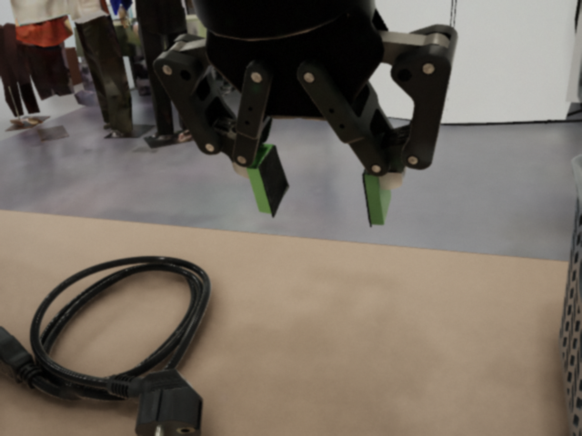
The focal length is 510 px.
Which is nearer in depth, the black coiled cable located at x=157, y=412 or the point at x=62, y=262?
the black coiled cable located at x=157, y=412
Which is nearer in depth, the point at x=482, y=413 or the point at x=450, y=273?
the point at x=482, y=413
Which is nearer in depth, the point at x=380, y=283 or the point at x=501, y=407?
the point at x=501, y=407
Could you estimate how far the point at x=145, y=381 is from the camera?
about 299 mm
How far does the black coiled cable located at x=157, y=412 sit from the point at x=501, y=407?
about 204 mm
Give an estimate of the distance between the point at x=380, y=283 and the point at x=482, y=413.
about 148 mm
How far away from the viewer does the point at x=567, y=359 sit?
about 312 mm
